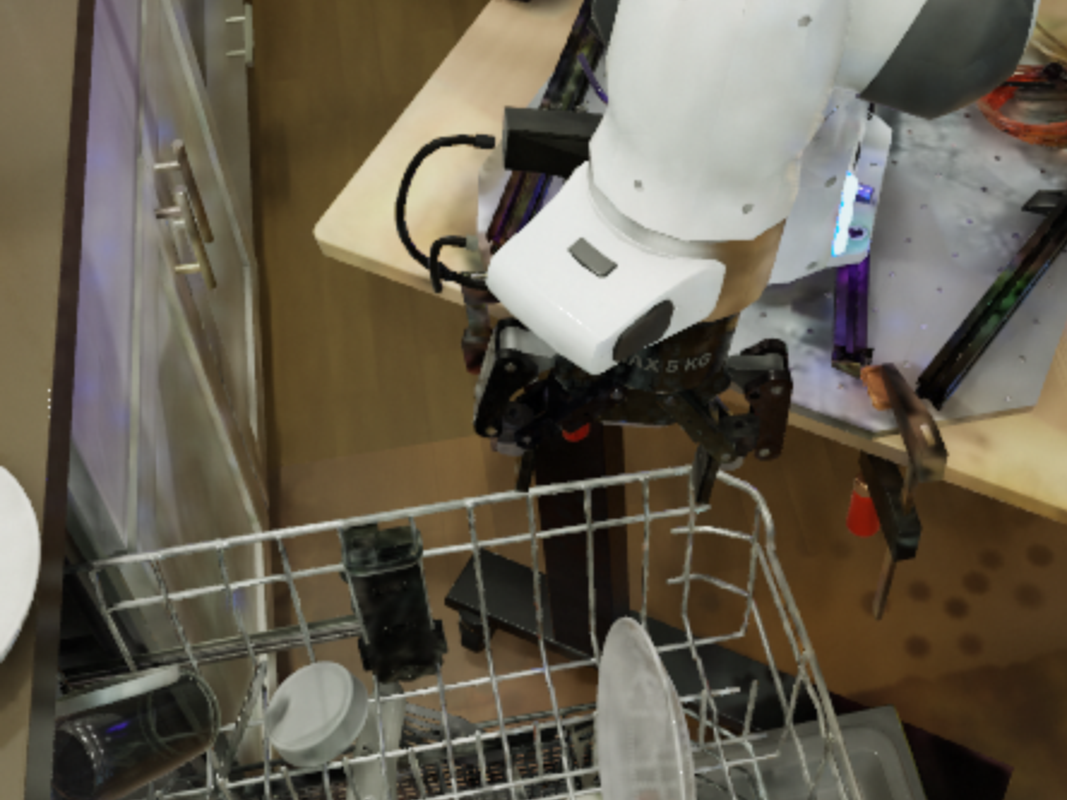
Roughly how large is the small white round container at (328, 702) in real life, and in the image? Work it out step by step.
Real span ≈ 7.4 cm
Edges: (277, 751), (354, 675)
Apparent span = √((354 − 277)² + (751 − 675)²) = 108 px
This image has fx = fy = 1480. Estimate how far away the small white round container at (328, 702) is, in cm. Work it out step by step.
Distance = focal length × real span / apparent span = 1480 × 7.4 / 108 = 101.4 cm
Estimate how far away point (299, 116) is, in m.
2.395
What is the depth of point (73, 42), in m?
1.092
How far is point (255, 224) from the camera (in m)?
2.243
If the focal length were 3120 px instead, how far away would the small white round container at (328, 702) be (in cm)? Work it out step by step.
Distance = focal length × real span / apparent span = 3120 × 7.4 / 108 = 213.8 cm
